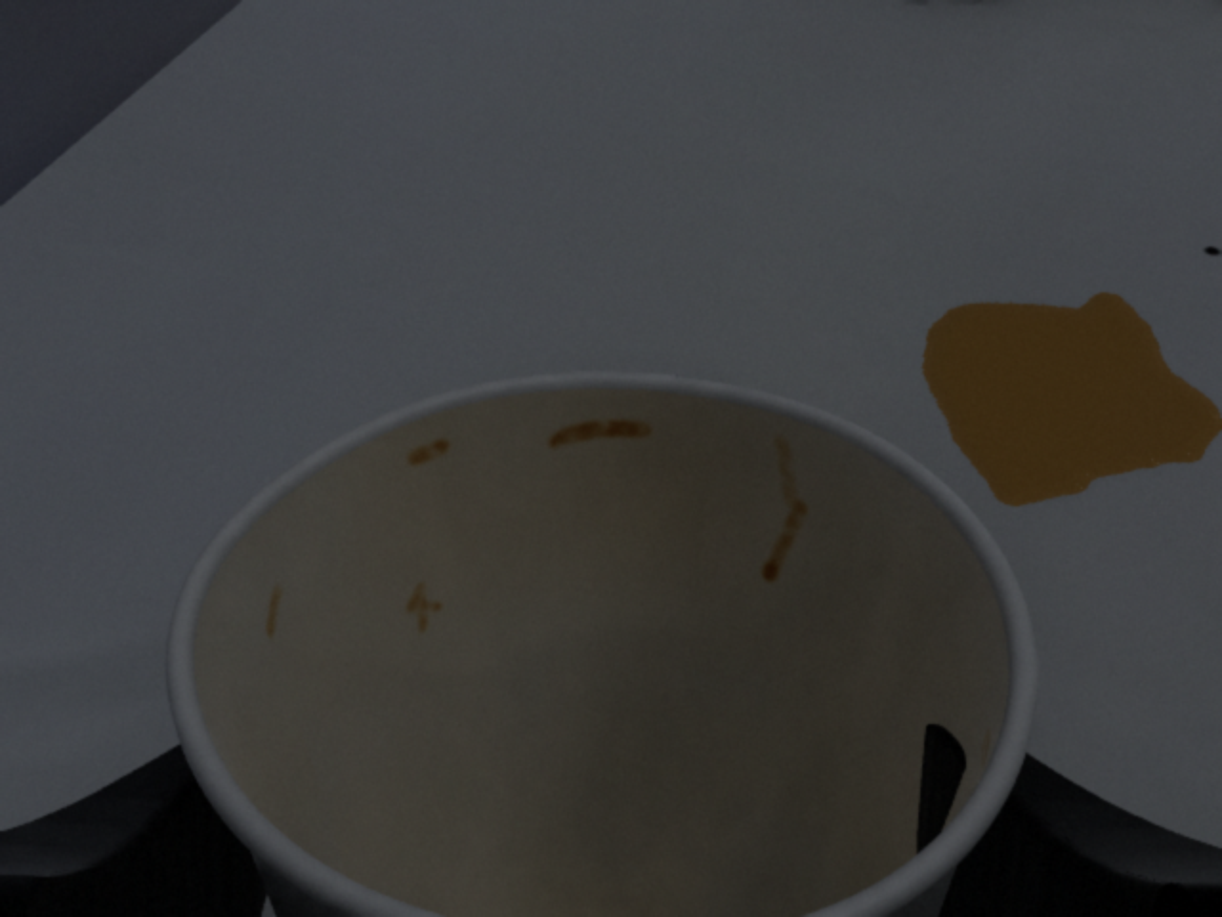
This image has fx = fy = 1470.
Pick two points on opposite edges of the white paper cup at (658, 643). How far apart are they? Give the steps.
True size ≈ 8.4 cm
Endpoints: (166, 643), (1034, 643)
Size in pixels = 1034 - 166 = 868 px
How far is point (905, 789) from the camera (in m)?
0.175
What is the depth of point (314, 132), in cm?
45.6
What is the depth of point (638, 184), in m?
0.427
